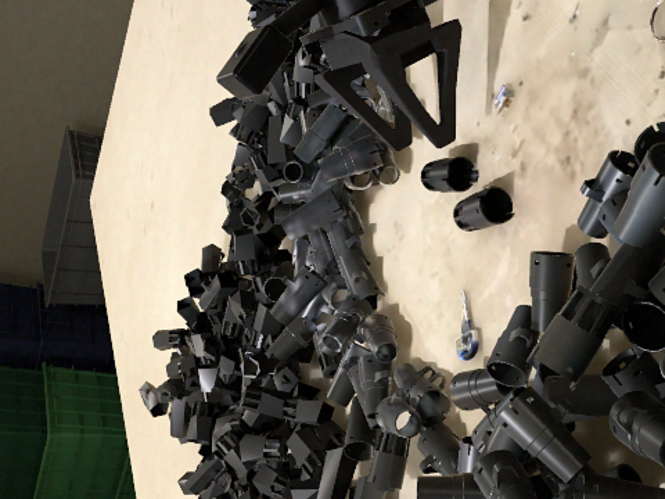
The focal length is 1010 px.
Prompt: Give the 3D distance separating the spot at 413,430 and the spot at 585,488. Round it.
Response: I get 23 centimetres.

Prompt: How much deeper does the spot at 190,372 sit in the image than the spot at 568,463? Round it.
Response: It's 62 centimetres farther away.

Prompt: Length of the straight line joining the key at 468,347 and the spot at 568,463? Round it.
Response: ~19 centimetres

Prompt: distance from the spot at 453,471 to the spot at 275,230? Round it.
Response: Somewhere around 40 centimetres.

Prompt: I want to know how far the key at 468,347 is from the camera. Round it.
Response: About 66 centimetres.

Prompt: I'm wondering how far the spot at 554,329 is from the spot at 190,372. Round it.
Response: approx 70 centimetres

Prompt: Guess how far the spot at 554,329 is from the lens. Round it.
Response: Approximately 45 centimetres.

